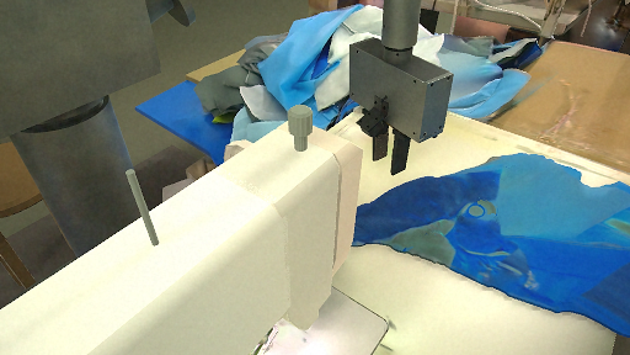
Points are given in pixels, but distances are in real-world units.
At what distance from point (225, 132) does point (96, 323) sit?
1.040 m

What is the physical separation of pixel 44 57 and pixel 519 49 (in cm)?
116.1

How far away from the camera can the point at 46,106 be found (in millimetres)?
560

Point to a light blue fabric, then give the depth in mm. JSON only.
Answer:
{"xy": [485, 101], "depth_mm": 894}

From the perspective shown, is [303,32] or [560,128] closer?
[560,128]

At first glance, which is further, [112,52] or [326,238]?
[112,52]

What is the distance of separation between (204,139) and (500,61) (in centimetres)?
88.5

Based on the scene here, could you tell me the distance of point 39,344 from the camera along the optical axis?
7.51 inches

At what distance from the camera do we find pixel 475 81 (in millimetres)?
1052

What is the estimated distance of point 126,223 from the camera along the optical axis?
76.8 centimetres

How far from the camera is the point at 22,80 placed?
1.722 ft

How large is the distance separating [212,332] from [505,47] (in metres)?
1.241

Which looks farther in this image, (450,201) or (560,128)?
(560,128)

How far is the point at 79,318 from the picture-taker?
0.201 m

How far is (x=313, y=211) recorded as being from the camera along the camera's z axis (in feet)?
0.997

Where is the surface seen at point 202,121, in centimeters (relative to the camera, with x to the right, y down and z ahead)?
(-34.7, -17.2, 125.2)

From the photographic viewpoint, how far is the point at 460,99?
0.955 m

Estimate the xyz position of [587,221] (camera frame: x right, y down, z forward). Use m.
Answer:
(0.395, 0.063, 0.589)
